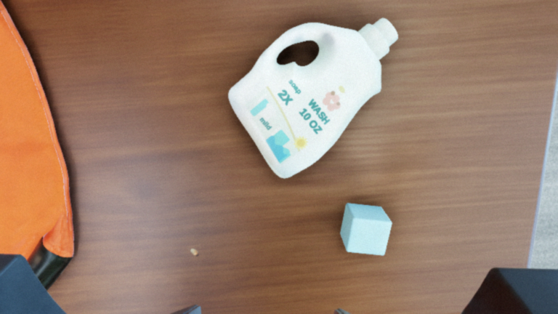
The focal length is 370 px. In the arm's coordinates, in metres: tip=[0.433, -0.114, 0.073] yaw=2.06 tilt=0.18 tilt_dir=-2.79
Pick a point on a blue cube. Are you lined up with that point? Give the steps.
Blue cube: at (362, 224)
Going straight down, the gripper lands at: (268, 217)
Error right in the picture ≈ 0.056 m
Error up in the picture ≈ 0.008 m
Picture right, in the arm's axes = (cos(yaw), sin(yaw)) = (cos(2.06), sin(2.06)) = (-0.470, 0.883)
Picture up, in the arm's axes = (-sin(yaw), cos(yaw)) = (-0.883, -0.470)
Move = error right × picture right + error up × picture up = 0.056 × (-0.470, 0.883) + 0.008 × (-0.883, -0.470) = (-0.033, 0.046) m
Goal = tip + move = (0.433, -0.114) + (-0.033, 0.046) = (0.400, -0.068) m
Distance to move = √((-0.033)² + 0.046²) = 0.057 m
Lined up (within 0.02 m)? 0.057 ≥ 0.02, so no
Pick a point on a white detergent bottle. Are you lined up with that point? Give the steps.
White detergent bottle: at (306, 102)
Going straight down, the gripper lands at: (268, 217)
Error right in the picture ≈ 0.018 m
Error up in the picture ≈ 0.081 m
Picture right, in the arm's axes = (cos(yaw), sin(yaw)) = (cos(2.06), sin(2.06)) = (-0.470, 0.883)
Picture up, in the arm's axes = (-sin(yaw), cos(yaw)) = (-0.883, -0.470)
Move = error right × picture right + error up × picture up = 0.018 × (-0.470, 0.883) + 0.081 × (-0.883, -0.470) = (-0.080, -0.022) m
Goal = tip + move = (0.433, -0.114) + (-0.080, -0.022) = (0.353, -0.136) m
Distance to move = √((-0.080)² + (-0.022)²) = 0.083 m
Lined up (within 0.02 m)? 0.083 ≥ 0.02, so no
